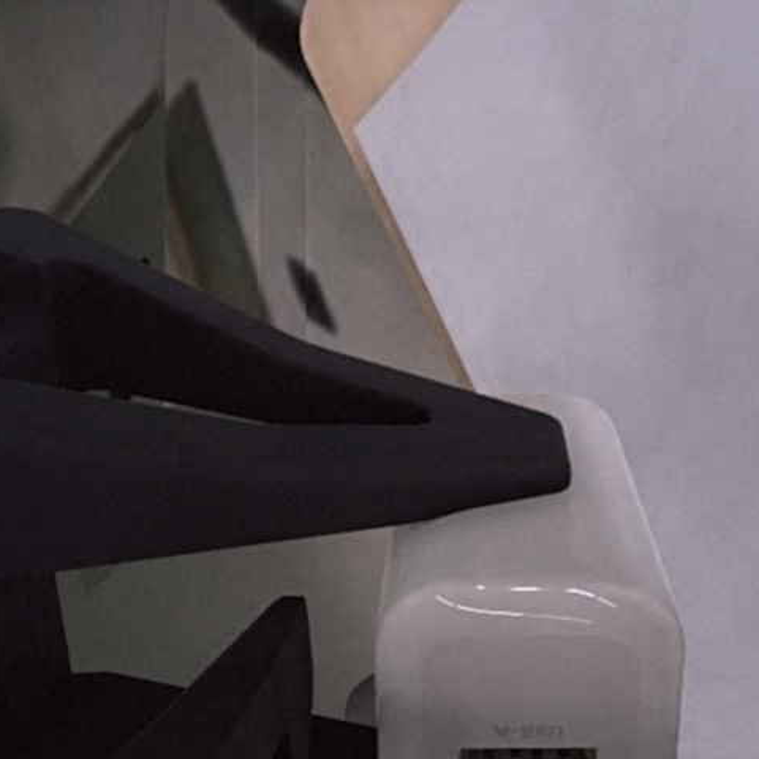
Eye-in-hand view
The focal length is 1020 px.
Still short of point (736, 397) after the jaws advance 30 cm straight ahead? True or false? False.
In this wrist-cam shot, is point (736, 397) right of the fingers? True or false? True.
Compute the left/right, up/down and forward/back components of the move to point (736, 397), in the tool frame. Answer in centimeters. It's 5.6 cm right, 4.4 cm down and 12.9 cm forward.
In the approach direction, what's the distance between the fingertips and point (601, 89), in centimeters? Looks like 20.1 cm.
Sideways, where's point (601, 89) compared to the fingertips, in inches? About 1.1 in right.
